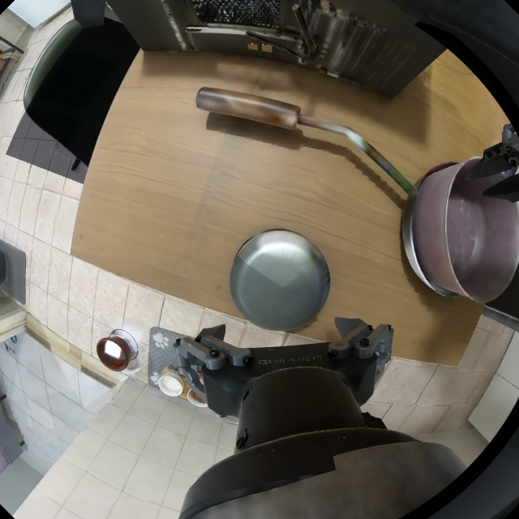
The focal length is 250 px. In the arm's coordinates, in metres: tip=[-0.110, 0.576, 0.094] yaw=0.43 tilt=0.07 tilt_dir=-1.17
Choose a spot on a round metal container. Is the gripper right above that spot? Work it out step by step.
Round metal container: pixel (295, 281)
Going straight down, the gripper lands at: (277, 309)
Offset right in the image ≈ 0.020 m
Offset up in the image ≈ 0.029 m
Image right, in the arm's axes = (cos(yaw), sin(yaw)) = (cos(0.43), sin(0.43)) = (0.909, 0.417)
Image up, in the arm's axes = (-sin(yaw), cos(yaw)) = (-0.417, 0.909)
Move = offset right · image right + offset up · image up = 0.020 · (0.909, 0.417) + 0.029 · (-0.417, 0.909) = (0.006, 0.035) m
New position = tip + move = (-0.110, 0.576) + (0.006, 0.035) = (-0.104, 0.611) m
Length of the move = √(0.006² + 0.035²) = 0.036 m
Lined up (within 0.02 m)? 0.036 ≥ 0.02, so no
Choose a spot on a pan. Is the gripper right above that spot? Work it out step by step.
Pan: pixel (255, 105)
Going straight down, the gripper lands at: (277, 309)
Offset right in the image ≈ -0.010 m
Offset up in the image ≈ 0.231 m
Image right, in the arm's axes = (cos(yaw), sin(yaw)) = (cos(0.43), sin(0.43)) = (0.909, 0.417)
Image up, in the arm's axes = (-sin(yaw), cos(yaw)) = (-0.417, 0.909)
Move = offset right · image right + offset up · image up = -0.010 · (0.909, 0.417) + 0.231 · (-0.417, 0.909) = (-0.105, 0.206) m
New position = tip + move = (-0.110, 0.576) + (-0.105, 0.206) = (-0.215, 0.782) m
Length of the move = √((-0.105)² + 0.206²) = 0.231 m
Lined up (within 0.02 m)? 0.231 ≥ 0.02, so no
